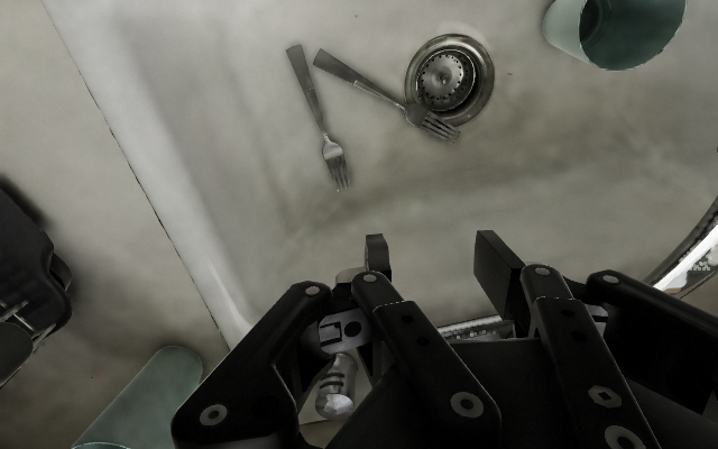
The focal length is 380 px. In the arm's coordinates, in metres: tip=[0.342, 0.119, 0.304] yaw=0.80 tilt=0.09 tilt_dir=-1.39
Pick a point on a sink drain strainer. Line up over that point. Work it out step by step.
Sink drain strainer: at (444, 81)
Spot straight below the gripper: (389, 112)
Offset right in the image ~ 0.074 m
Offset up in the image ~ 0.036 m
Image right, in the arm's axes = (cos(yaw), sin(yaw)) = (cos(0.80), sin(0.80)) = (0.697, 0.717)
Image up, in the arm's axes = (-sin(yaw), cos(yaw)) = (-0.717, 0.697)
Move = offset right * image right + offset up * image up = 0.074 * (0.697, 0.717) + 0.036 * (-0.717, 0.697) = (0.026, 0.078) m
New position = tip + move = (0.342, 0.119) + (0.026, 0.078) = (0.368, 0.197) m
Length of the move = sqrt(0.026**2 + 0.078**2) = 0.082 m
Lined up already (within 0.02 m)? 0.082 >= 0.02, so no
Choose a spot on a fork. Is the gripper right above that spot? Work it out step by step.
Fork: at (306, 82)
Spot straight below the gripper: (389, 112)
Offset right in the image ~ -0.103 m
Offset up in the image ~ 0.042 m
Image right, in the arm's axes = (cos(yaw), sin(yaw)) = (cos(0.80), sin(0.80)) = (0.697, 0.717)
Image up, in the arm's axes = (-sin(yaw), cos(yaw)) = (-0.717, 0.697)
Move = offset right * image right + offset up * image up = -0.103 * (0.697, 0.717) + 0.042 * (-0.717, 0.697) = (-0.102, -0.045) m
New position = tip + move = (0.342, 0.119) + (-0.102, -0.045) = (0.240, 0.074) m
Length of the move = sqrt((-0.102)**2 + (-0.045)**2) = 0.111 m
Lined up (within 0.02 m)? 0.111 >= 0.02, so no
